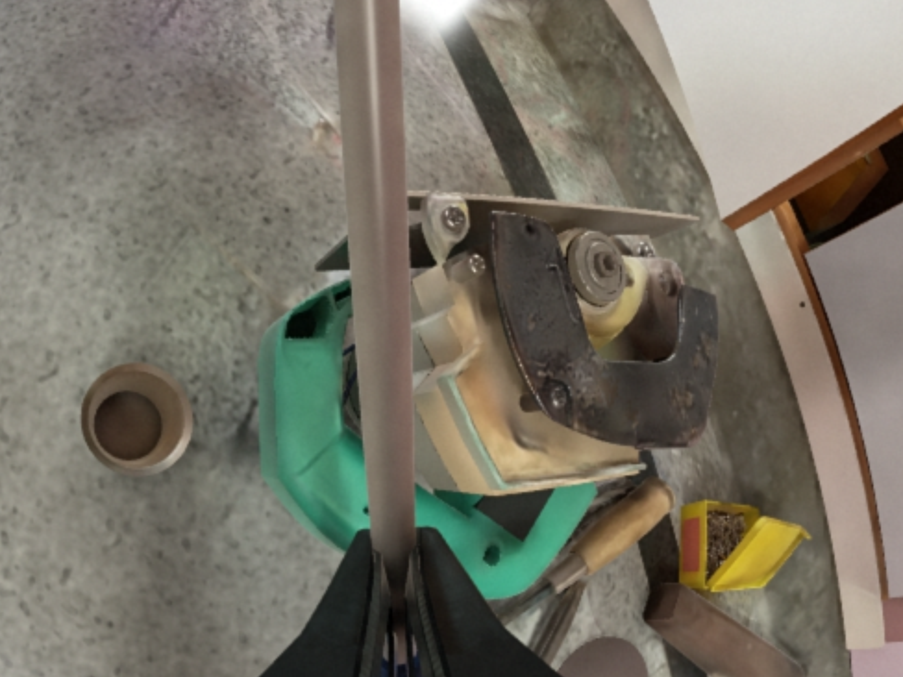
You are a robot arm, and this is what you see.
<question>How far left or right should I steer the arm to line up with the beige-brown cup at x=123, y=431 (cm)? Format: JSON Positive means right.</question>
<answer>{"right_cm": -14.6}</answer>
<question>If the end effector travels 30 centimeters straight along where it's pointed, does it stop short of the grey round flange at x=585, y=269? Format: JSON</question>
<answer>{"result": false}</answer>
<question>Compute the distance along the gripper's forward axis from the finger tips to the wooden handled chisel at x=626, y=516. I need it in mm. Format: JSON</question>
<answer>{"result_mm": 208}</answer>
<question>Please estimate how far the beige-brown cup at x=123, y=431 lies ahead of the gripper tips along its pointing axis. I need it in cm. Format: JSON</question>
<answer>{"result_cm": 18.1}</answer>
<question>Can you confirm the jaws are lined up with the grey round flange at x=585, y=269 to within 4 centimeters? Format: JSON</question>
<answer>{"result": false}</answer>
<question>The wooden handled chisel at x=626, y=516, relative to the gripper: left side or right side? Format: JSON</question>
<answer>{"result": "right"}</answer>
